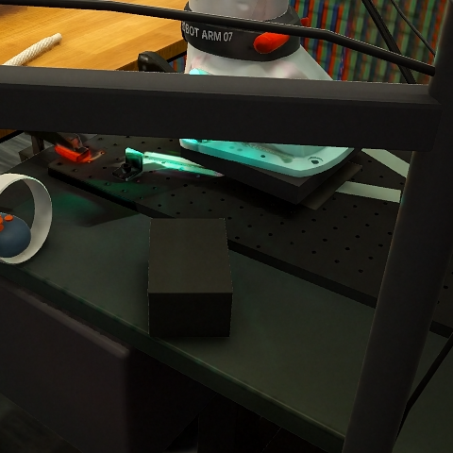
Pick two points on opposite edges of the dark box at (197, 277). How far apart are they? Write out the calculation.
Real size ~ 7.3 cm
Endpoints: (148, 277), (230, 277)
Size in pixels = 230 - 148 = 82 px
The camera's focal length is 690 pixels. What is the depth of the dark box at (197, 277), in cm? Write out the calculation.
Distance from the camera = focal length * real size / size in pixels = 690 * 7.3 / 82 = 61.4 cm
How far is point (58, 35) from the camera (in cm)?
118.3
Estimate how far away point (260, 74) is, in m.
0.741
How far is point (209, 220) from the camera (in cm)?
67.9
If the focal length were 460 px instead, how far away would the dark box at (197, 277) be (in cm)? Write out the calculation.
Distance from the camera = focal length * real size / size in pixels = 460 * 7.3 / 82 = 41.0 cm
